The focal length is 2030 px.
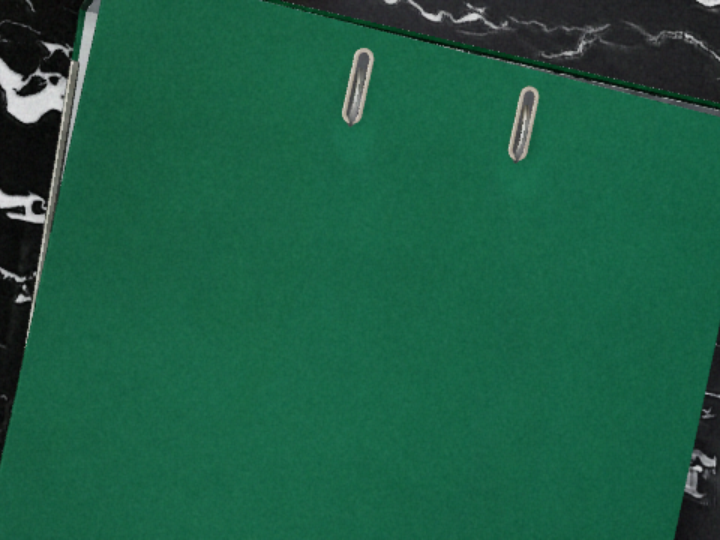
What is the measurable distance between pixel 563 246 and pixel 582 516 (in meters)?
0.12

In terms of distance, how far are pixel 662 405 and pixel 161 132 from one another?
0.875 ft

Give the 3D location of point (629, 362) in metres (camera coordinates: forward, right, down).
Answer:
(0.939, 0.125, 0.043)

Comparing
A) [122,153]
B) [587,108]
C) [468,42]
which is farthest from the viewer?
[468,42]

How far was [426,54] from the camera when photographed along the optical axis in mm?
907

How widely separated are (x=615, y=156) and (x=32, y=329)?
0.28 meters

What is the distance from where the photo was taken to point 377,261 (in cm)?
90.5

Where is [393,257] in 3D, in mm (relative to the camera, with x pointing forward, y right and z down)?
(907, 15, -6)

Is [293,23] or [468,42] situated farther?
[468,42]

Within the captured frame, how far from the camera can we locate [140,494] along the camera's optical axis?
0.88m

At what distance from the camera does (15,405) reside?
0.86 m

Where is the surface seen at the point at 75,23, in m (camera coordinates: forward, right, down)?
(0.934, -0.131, -0.114)

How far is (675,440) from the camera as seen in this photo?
94.7cm

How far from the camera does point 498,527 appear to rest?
0.93 meters

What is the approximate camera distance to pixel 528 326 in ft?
3.04

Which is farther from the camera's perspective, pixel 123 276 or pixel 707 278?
pixel 707 278

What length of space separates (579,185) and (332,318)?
0.13 meters

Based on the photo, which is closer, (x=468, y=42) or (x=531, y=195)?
(x=531, y=195)

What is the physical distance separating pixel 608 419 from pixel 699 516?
85 millimetres

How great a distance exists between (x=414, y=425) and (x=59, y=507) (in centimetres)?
16.3

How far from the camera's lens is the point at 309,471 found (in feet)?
2.96

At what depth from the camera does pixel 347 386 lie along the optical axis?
0.90 metres

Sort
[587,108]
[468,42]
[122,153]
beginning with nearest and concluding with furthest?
[122,153], [587,108], [468,42]
